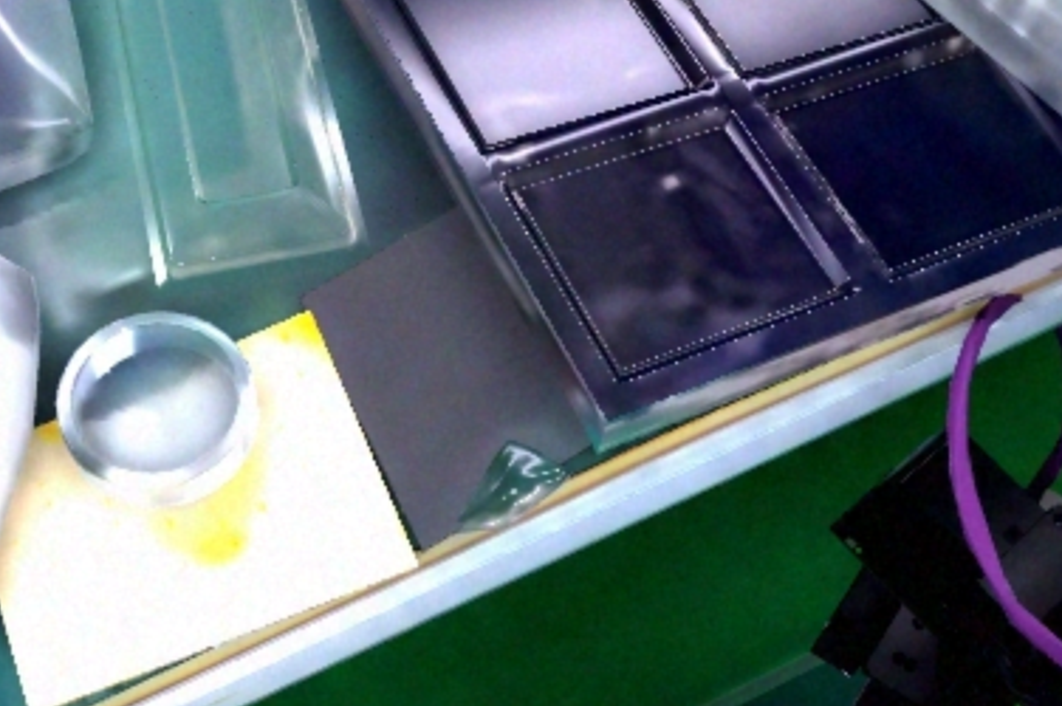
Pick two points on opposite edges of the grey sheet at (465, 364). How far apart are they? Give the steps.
Physical span ~ 6.9 cm
Edge pixels: (361, 423), (528, 329)
Apparent span = sqrt((528 - 361)**2 + (423 - 329)**2) = 192 px
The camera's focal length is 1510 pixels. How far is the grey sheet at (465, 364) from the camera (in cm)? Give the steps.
Distance = focal length * physical span / apparent span = 1510 * 6.9 / 192 = 54.3 cm
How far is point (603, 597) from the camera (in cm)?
98.2
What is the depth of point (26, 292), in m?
0.518
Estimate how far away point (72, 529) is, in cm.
50.1
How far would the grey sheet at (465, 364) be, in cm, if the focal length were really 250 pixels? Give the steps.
Distance = focal length * physical span / apparent span = 250 * 6.9 / 192 = 9.0 cm
